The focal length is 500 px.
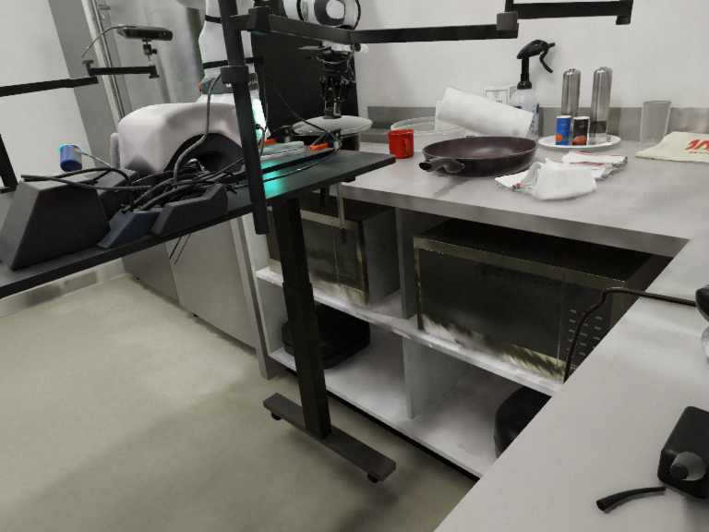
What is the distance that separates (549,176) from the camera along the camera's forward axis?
105.3 centimetres

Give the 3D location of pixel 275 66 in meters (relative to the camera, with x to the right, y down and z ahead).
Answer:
(-0.309, -0.780, 1.970)

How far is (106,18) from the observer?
2.241 m

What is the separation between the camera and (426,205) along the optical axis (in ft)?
3.877

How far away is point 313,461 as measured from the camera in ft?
5.525

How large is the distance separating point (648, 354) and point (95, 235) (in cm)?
71.7

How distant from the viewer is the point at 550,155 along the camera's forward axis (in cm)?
145.6

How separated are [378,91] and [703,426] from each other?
2.034m

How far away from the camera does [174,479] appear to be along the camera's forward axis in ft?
5.469

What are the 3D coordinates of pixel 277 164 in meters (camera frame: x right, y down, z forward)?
(-0.166, -0.217, 1.079)

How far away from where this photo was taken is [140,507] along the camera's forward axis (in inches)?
61.94

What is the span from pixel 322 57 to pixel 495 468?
121.9cm

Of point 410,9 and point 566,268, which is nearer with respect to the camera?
point 566,268

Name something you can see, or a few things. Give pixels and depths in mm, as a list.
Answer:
- black pan (494, 150): 1504 mm
- white paper towel roll (493, 123): 1565 mm

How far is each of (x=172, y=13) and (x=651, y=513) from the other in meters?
1.993

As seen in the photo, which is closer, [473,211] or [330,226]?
[473,211]

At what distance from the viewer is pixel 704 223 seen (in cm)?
86.8

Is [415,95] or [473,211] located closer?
[473,211]
